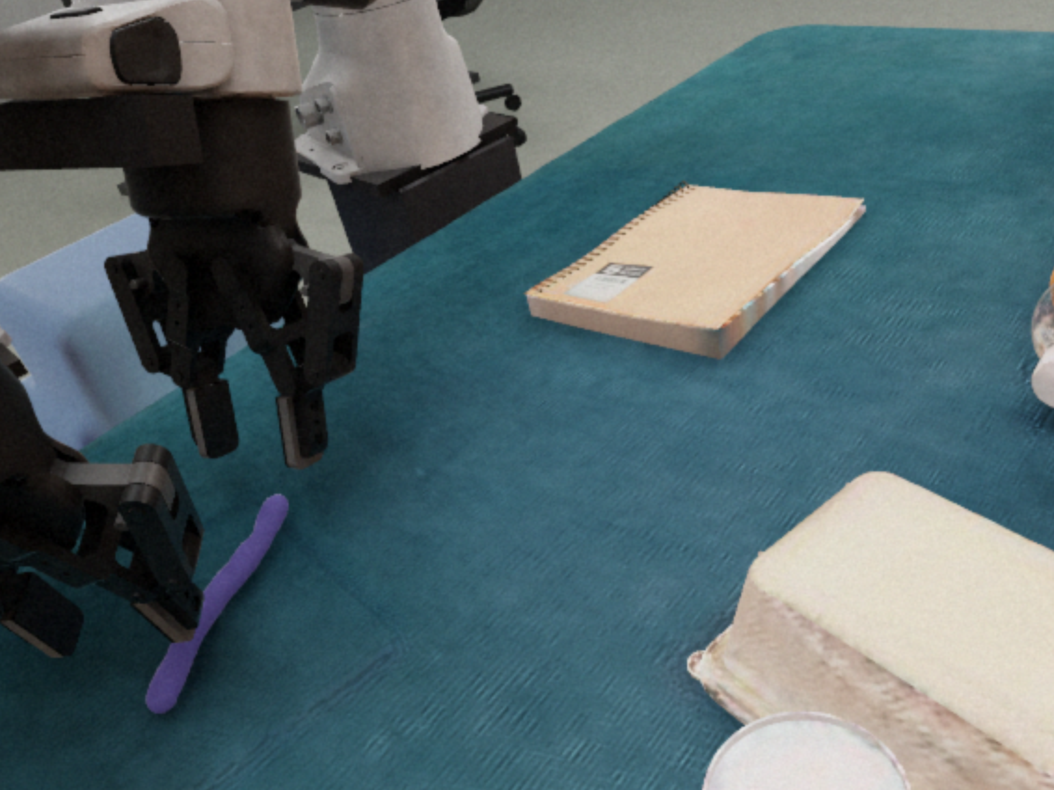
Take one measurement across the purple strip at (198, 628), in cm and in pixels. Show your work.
True size ≈ 8.6 cm
Endpoints: (150, 711), (240, 559)
Size in pixels = sqrt((240 - 150)^2 + (711 - 559)^2) = 177 px
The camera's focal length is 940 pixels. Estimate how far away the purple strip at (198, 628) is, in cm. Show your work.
Distance from the camera = focal length * true size / size in pixels = 940 * 8.6 / 177 = 45.7 cm
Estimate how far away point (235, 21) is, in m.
0.38
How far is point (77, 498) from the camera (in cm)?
31.5
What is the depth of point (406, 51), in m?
0.84
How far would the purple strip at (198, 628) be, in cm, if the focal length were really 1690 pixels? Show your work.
Distance from the camera = focal length * true size / size in pixels = 1690 * 8.6 / 177 = 82.1 cm
